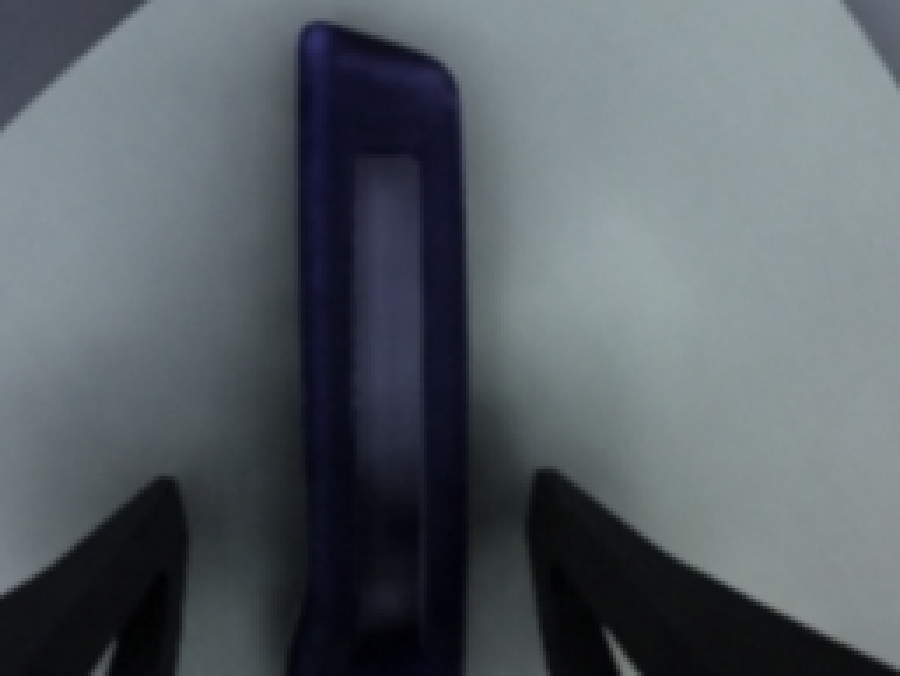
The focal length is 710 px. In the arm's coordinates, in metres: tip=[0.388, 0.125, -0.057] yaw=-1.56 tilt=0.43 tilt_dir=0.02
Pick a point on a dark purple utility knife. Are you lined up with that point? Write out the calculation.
Dark purple utility knife: at (369, 145)
Spot straight below the gripper: (356, 493)
Error right in the picture ≈ 0.003 m
Error up in the picture ≈ 0.055 m
Picture right, in the arm's axes = (cos(yaw), sin(yaw)) = (cos(-1.56), sin(-1.56)) = (0.011, -1.000)
Picture up, in the arm's axes = (-sin(yaw), cos(yaw)) = (1.000, 0.011)
Move = error right × picture right + error up × picture up = 0.003 × (0.011, -1.000) + 0.055 × (1.000, 0.011) = (0.055, -0.002) m
Goal = tip + move = (0.388, 0.125) + (0.055, -0.002) = (0.443, 0.123) m
Length of the move = √(0.055² + (-0.002)²) = 0.055 m
Lined up (within 0.02 m)? 0.055 ≥ 0.02, so no
